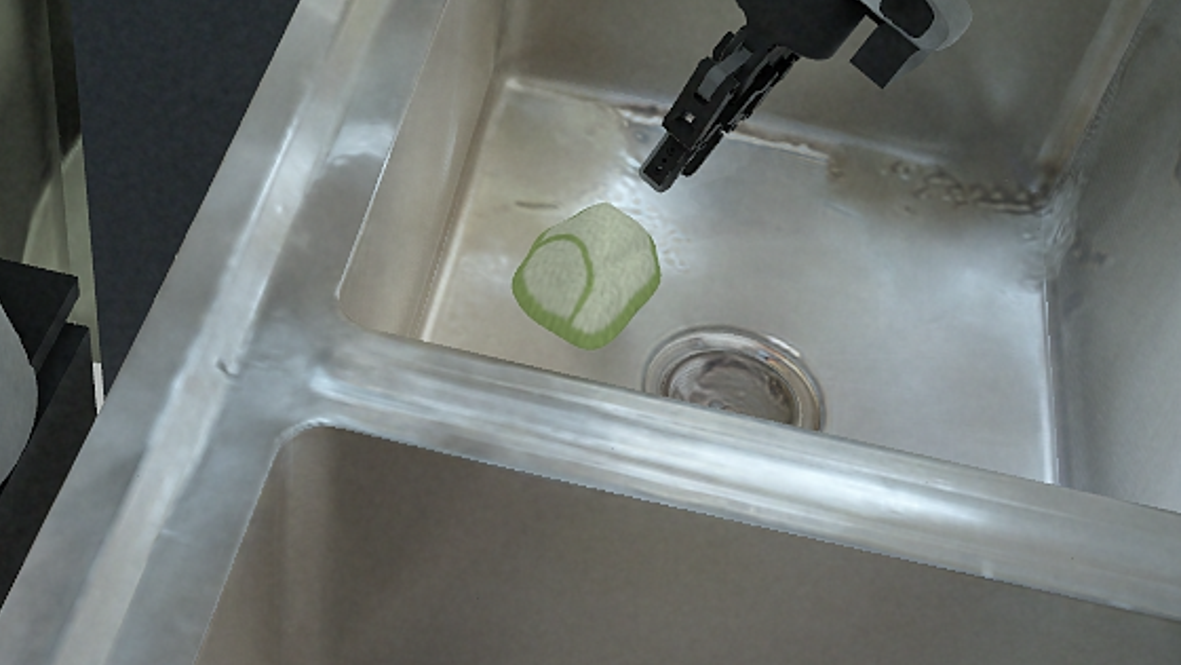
Determine whether the green white scrap is wider than 3.2cm.
A: No
B: Yes
B
Could you estimate how far the green white scrap is from the camera?
A: 24cm
B: 39cm
C: 63cm
D: 102cm
D
